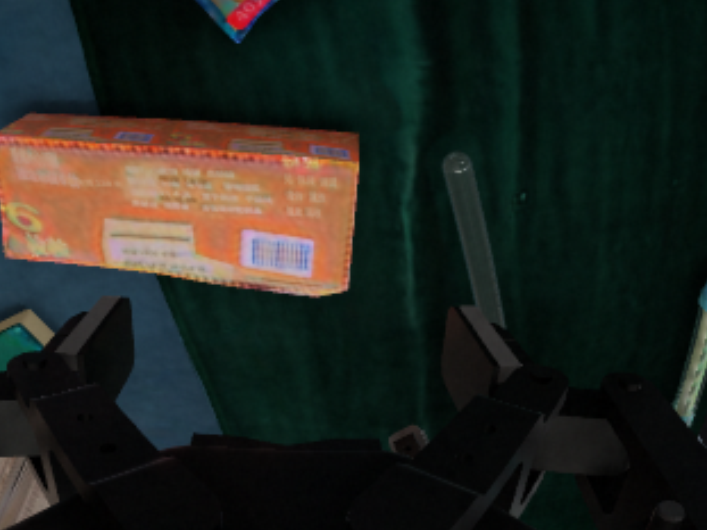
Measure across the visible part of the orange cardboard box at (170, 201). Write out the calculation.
Actual span ≈ 9.4 cm
Edge pixels: (164, 274), (177, 120)
Span in pixels = √((177 - 164)² + (274 - 120)²) = 155 px
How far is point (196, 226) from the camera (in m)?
0.32
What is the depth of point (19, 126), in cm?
31.7
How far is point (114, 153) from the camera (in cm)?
30.5
